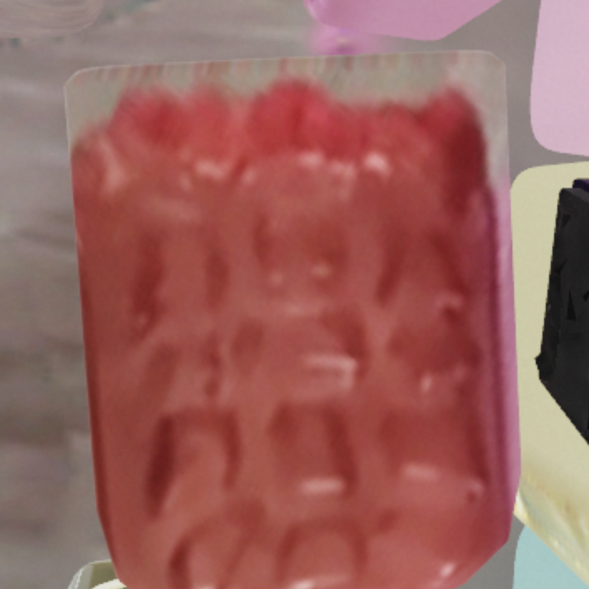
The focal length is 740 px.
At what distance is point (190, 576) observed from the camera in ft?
0.32

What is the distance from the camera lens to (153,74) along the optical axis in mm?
89

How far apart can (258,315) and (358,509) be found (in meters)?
0.03

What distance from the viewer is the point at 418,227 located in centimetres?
9.7

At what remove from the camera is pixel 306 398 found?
0.320 ft

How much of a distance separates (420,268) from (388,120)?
0.02 m

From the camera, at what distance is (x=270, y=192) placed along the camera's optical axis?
0.09 metres

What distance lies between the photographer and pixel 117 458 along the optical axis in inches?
3.77

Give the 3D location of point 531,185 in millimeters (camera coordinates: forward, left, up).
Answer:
(116, -37, 17)

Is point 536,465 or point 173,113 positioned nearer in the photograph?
point 173,113

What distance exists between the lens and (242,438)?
0.10 m

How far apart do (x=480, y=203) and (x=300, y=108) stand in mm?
27

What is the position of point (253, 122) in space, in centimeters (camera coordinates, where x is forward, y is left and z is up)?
(9.2, 0.5, 2.2)

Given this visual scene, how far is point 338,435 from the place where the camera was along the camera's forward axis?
0.324ft
